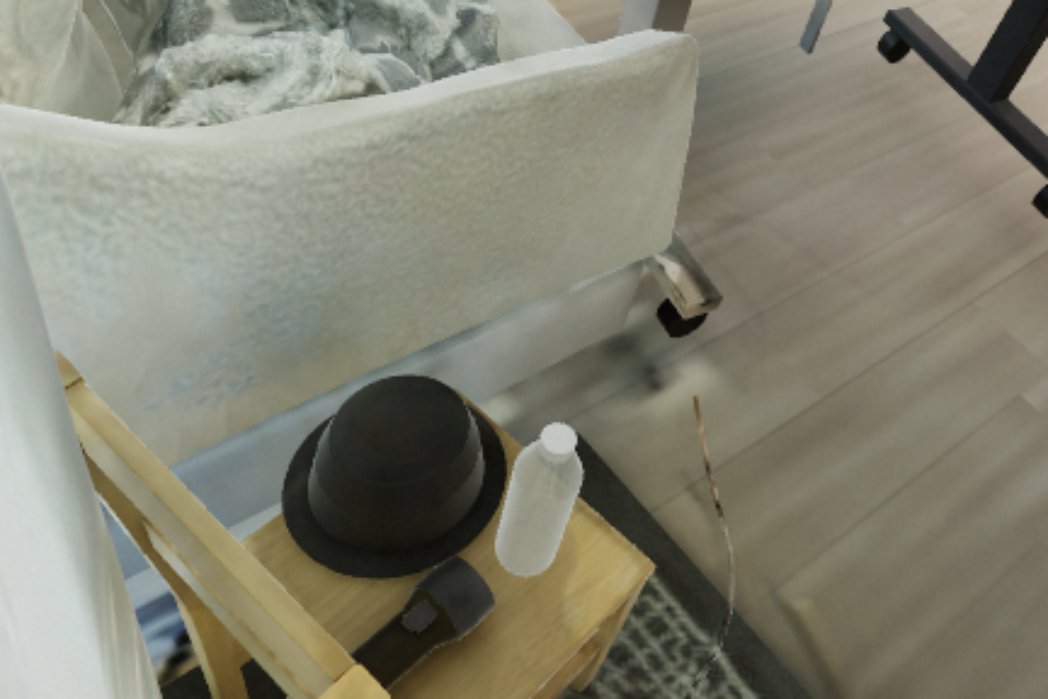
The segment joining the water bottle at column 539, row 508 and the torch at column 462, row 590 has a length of 10.3 cm.
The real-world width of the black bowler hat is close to 20.0 cm.
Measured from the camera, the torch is 80.5 cm away.
